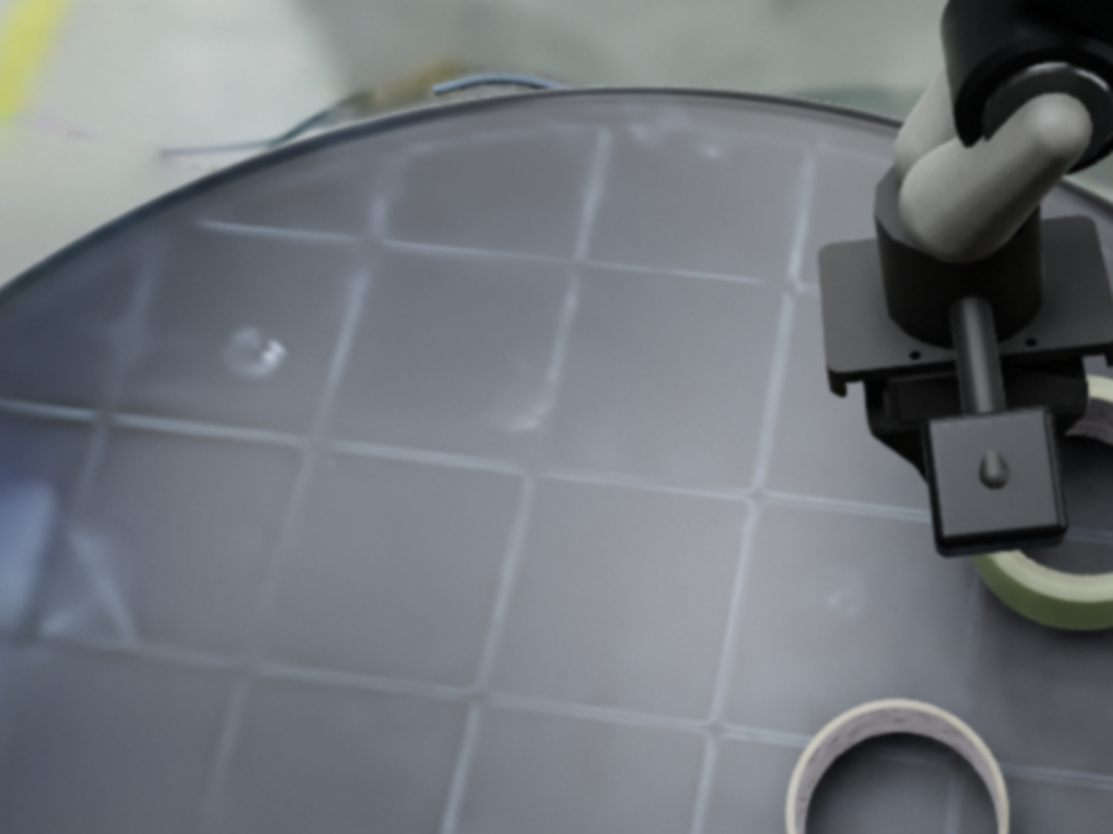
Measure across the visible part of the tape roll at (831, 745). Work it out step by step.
True span ≈ 8.5 cm
Edge pixels: (786, 821), (1008, 821)
Span in the image = 1008 - 786 = 222 px
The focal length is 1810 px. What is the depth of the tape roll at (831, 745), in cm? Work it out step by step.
Distance from the camera = focal length · true span / span in the image = 1810 · 8.5 / 222 = 69.3 cm
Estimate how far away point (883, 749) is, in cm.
74.9
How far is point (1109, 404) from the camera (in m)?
0.762
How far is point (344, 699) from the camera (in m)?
0.777
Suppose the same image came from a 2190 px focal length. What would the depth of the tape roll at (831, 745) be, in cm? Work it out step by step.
Distance from the camera = focal length · true span / span in the image = 2190 · 8.5 / 222 = 83.9 cm
